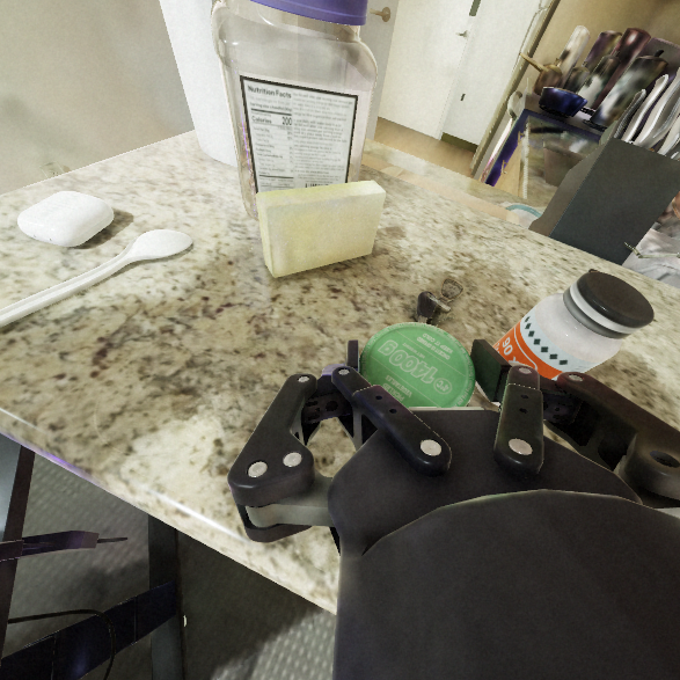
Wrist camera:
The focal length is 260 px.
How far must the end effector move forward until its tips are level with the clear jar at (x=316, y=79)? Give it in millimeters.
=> 119
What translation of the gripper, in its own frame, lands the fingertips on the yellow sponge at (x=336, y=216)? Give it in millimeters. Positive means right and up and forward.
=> (-58, 80, 105)
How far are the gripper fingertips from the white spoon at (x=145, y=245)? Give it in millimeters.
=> 243
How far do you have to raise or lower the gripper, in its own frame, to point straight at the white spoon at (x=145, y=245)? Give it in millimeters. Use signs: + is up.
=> 58
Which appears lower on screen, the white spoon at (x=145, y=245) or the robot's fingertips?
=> the robot's fingertips
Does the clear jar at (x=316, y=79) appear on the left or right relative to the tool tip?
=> left
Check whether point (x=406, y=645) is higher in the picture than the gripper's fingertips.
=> no
